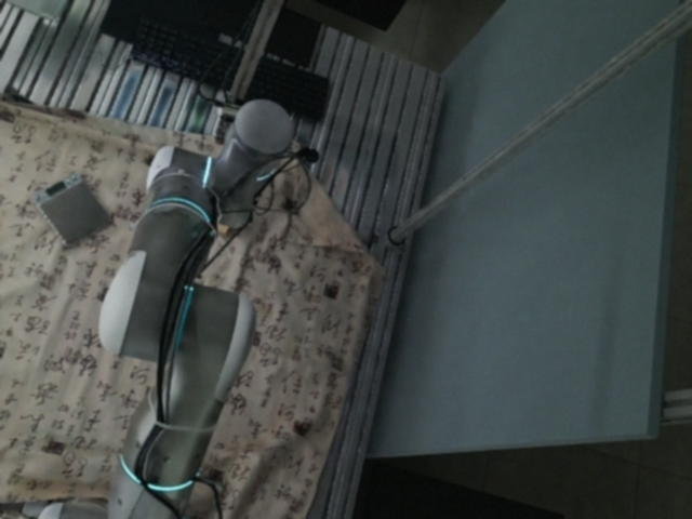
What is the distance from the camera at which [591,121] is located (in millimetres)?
1169

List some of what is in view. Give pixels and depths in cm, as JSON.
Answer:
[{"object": "black keyboard", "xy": [180, 45], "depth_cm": 166.3}]

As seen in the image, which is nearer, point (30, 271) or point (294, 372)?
point (30, 271)

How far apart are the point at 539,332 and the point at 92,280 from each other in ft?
2.900

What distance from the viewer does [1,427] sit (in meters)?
1.351

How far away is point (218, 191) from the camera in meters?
1.141

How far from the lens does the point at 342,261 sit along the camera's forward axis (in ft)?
5.450

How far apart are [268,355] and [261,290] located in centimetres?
14.3

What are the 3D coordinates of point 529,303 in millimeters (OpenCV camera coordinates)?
(294, 70, 1174)

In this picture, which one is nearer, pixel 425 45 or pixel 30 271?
pixel 30 271

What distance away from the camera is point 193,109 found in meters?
1.650

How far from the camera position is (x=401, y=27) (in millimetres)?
2843

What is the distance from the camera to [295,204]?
5.426ft

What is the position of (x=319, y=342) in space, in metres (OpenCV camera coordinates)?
(-0.058, 0.180, 1.595)

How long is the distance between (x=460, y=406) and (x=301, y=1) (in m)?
1.917

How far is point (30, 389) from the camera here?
1.385 metres

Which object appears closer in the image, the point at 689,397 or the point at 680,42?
the point at 689,397

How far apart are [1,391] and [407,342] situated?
0.828m
